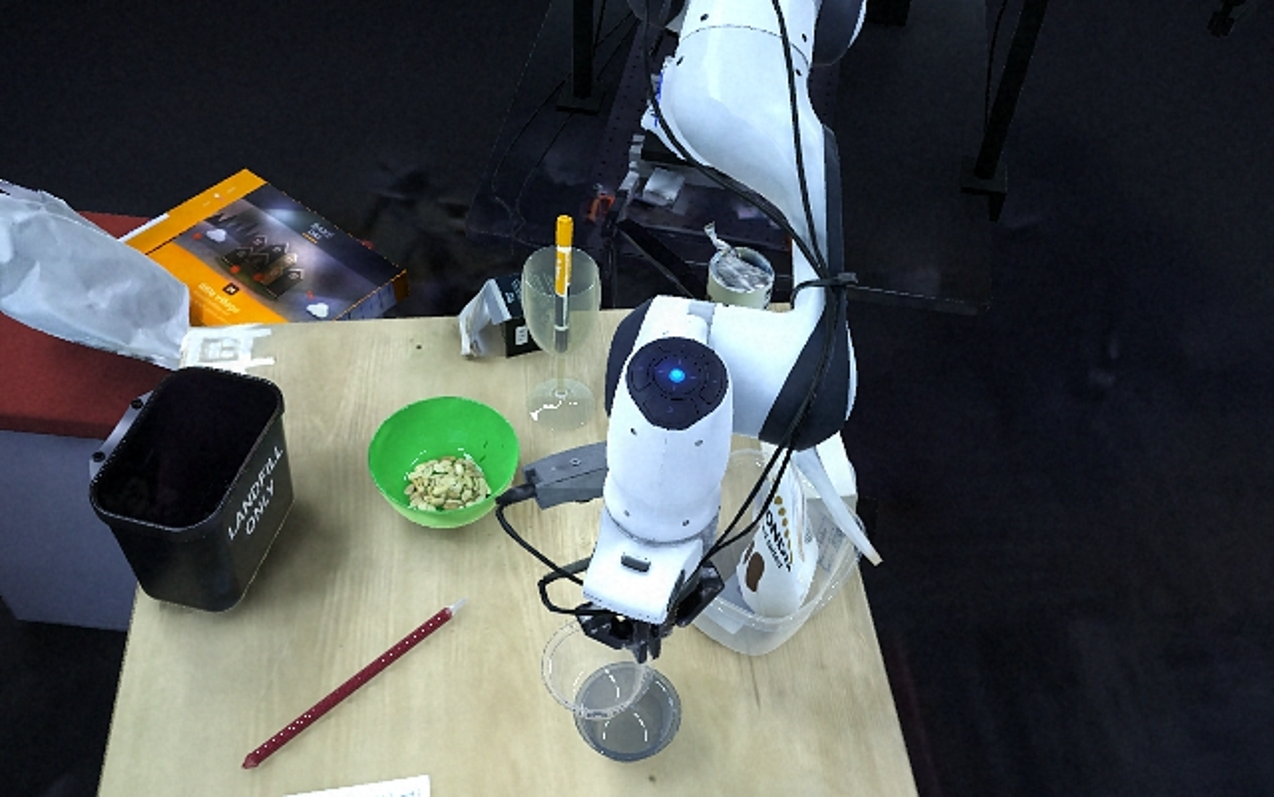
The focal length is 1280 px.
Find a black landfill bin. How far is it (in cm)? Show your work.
Location: (233, 451)
Edges: (138, 581), (249, 374)
Apparent span = √((249 - 138)² + (581 - 374)²) = 235 px
Real span ≈ 22.2 cm
Depth = focal length · real span / apparent span = 1280 · 22.2 / 235 = 120.9 cm
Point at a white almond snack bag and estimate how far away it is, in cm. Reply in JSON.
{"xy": [767, 558], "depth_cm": 124.7}
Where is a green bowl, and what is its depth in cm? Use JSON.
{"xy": [500, 447], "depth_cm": 138.1}
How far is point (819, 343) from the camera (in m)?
0.934
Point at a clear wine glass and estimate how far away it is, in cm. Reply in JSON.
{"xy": [552, 331], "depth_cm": 132.6}
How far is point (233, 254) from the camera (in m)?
1.817
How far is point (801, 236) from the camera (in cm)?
98.2
